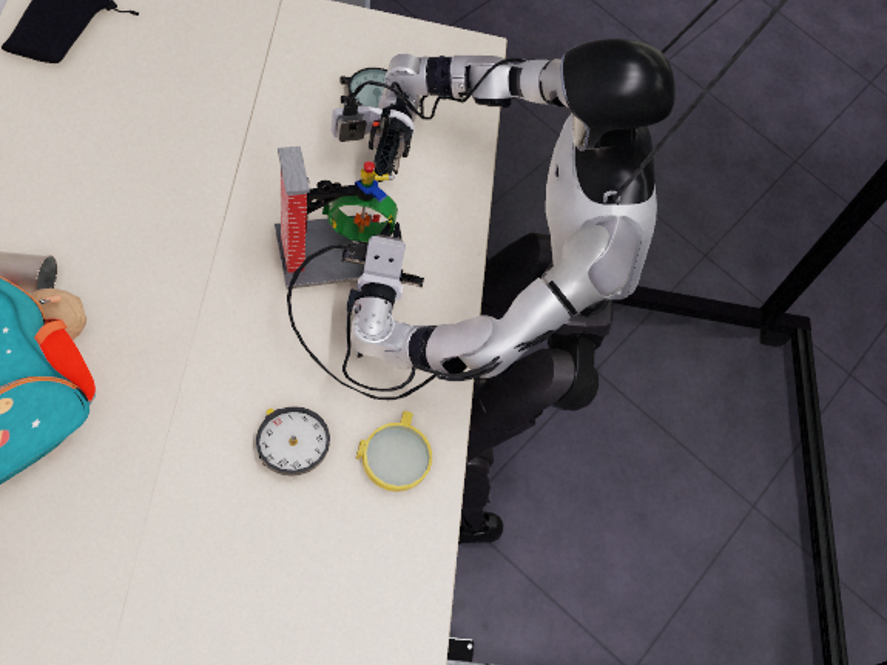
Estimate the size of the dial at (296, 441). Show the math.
Physical span ~ 9.6 cm
Opposite edges: (256, 441), (329, 441)
Span in pixels = 329 - 256 = 73 px
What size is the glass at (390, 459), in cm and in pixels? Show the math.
Physical span ~ 9.9 cm
Opposite edges: (367, 475), (426, 438)
Span in pixels = sqrt((426 - 367)**2 + (475 - 438)**2) = 70 px
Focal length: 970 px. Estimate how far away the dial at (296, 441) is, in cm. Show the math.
Depth = focal length * physical span / span in pixels = 970 * 9.6 / 73 = 127.6 cm
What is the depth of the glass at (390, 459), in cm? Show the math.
Depth = focal length * physical span / span in pixels = 970 * 9.9 / 70 = 137.2 cm
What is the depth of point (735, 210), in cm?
278.3
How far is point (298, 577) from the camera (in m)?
1.256
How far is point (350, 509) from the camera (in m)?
1.316
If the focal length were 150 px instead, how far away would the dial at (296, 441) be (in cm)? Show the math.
Depth = focal length * physical span / span in pixels = 150 * 9.6 / 73 = 19.7 cm
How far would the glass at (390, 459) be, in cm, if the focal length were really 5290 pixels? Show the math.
Depth = focal length * physical span / span in pixels = 5290 * 9.9 / 70 = 748.2 cm
